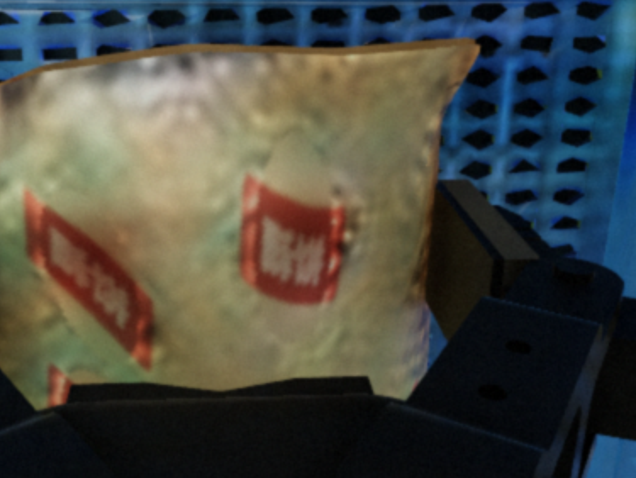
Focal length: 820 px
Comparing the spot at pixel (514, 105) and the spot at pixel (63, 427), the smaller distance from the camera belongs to the spot at pixel (63, 427).
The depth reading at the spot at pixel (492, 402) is 7.2 cm.
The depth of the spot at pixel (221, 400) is 8.1 cm.
